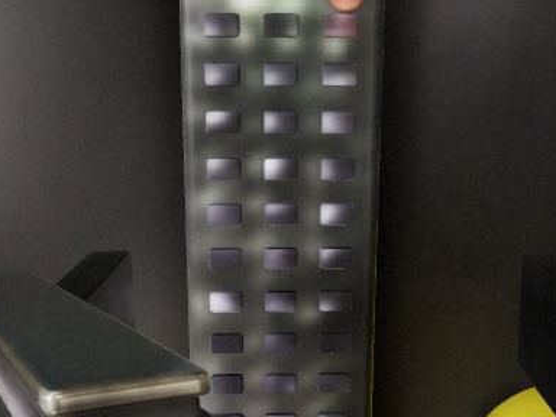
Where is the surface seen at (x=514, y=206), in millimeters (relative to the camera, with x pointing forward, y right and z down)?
(195, 61, -1)

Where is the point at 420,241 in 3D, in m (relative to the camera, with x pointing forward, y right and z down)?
(0.197, 0.037, 0.009)

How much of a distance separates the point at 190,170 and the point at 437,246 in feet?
0.23

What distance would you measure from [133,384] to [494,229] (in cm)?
16.9

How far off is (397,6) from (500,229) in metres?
0.06

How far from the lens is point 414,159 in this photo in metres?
0.19

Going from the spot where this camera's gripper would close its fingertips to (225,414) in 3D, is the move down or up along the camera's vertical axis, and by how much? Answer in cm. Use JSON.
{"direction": "down", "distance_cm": 3.4}

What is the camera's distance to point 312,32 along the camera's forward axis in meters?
0.16

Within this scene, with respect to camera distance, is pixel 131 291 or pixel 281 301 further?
pixel 281 301

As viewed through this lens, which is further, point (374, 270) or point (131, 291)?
point (374, 270)

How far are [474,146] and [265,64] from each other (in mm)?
61

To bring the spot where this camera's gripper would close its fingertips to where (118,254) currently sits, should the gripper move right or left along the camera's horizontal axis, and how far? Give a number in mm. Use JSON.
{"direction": "left", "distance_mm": 36}

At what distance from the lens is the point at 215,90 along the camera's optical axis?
16.7 cm

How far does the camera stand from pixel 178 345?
20.3 centimetres

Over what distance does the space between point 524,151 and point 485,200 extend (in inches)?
0.62

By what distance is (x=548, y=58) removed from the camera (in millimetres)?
188

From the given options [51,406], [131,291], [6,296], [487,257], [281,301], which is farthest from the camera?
[487,257]

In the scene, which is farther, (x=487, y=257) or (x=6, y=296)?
(x=487, y=257)

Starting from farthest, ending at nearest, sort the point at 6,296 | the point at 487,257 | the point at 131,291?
the point at 487,257 > the point at 131,291 > the point at 6,296

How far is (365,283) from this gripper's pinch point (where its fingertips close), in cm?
3.8

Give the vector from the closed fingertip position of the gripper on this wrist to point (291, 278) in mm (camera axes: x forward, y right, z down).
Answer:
(35, -6, 0)

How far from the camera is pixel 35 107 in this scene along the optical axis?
0.626ft

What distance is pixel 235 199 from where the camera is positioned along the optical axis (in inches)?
6.79

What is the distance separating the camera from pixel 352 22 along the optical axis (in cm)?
16.3

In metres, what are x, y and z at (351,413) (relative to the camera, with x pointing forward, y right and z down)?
(0.186, 0.018, 0.050)

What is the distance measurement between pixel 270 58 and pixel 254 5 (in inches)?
0.46

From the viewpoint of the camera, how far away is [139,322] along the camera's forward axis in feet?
0.66
